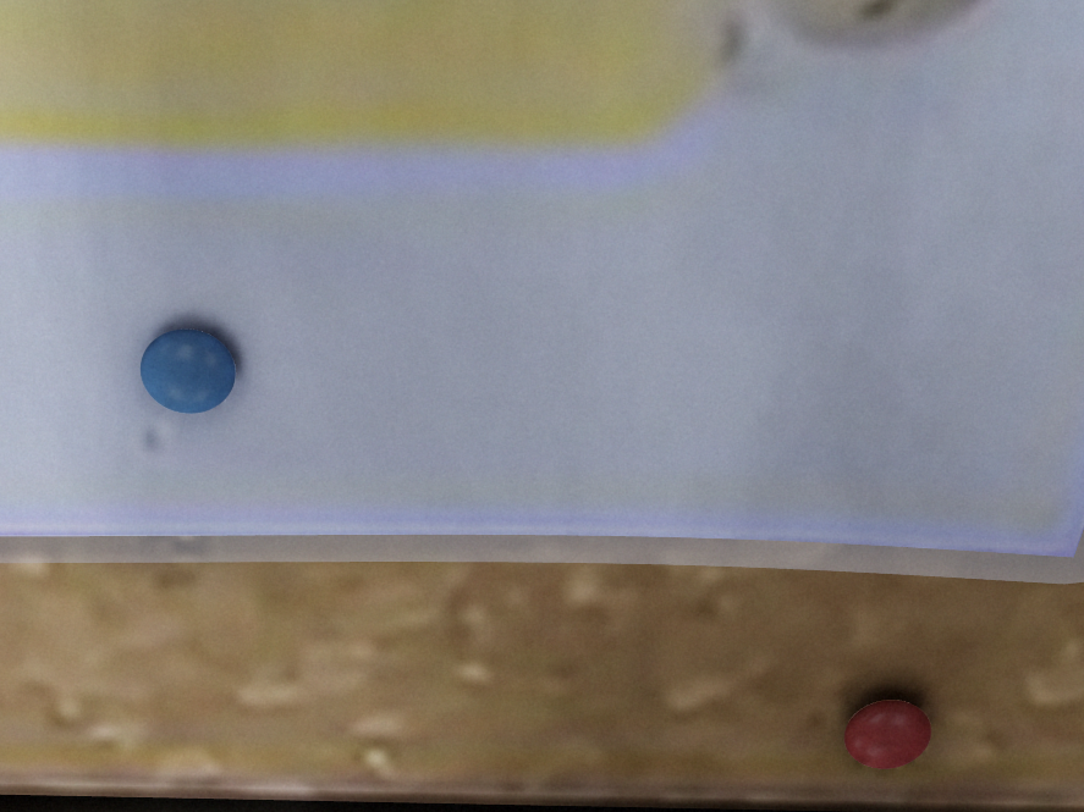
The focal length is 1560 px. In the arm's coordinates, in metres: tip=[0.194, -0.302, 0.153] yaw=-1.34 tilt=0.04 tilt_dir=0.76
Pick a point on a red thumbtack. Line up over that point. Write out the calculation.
Red thumbtack: pixel (864, 736)
Spot straight below the gripper: (299, 240)
Error right in the image ≈ 0.065 m
Error up in the image ≈ -0.060 m
Image right, in the arm's axes = (cos(yaw), sin(yaw)) = (cos(-1.34), sin(-1.34)) = (0.229, -0.973)
Image up, in the arm's axes = (-sin(yaw), cos(yaw)) = (0.973, 0.229)
Move = error right · image right + error up · image up = 0.065 · (0.229, -0.973) + (-0.060) · (0.973, 0.229) = (-0.043, -0.077) m
Goal = tip + move = (0.194, -0.302) + (-0.043, -0.077) = (0.151, -0.379) m
Length of the move = √((-0.043)² + (-0.077)²) = 0.088 m
Lined up before the move (within 0.02 m)? 0.088 ≥ 0.02, so no
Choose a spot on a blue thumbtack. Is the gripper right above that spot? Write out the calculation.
Blue thumbtack: pixel (186, 366)
Spot straight below the gripper: (299, 240)
Error right in the image ≈ -0.011 m
Error up in the image ≈ -0.013 m
Image right, in the arm's axes = (cos(yaw), sin(yaw)) = (cos(-1.34), sin(-1.34)) = (0.229, -0.973)
Image up, in the arm's axes = (-sin(yaw), cos(yaw)) = (0.973, 0.229)
Move = error right · image right + error up · image up = -0.011 · (0.229, -0.973) + (-0.013) · (0.973, 0.229) = (-0.015, 0.008) m
Goal = tip + move = (0.194, -0.302) + (-0.015, 0.008) = (0.179, -0.294) m
Length of the move = √((-0.015)² + 0.008²) = 0.017 m
Lined up (within 0.02 m)? 0.017 < 0.02, so yes
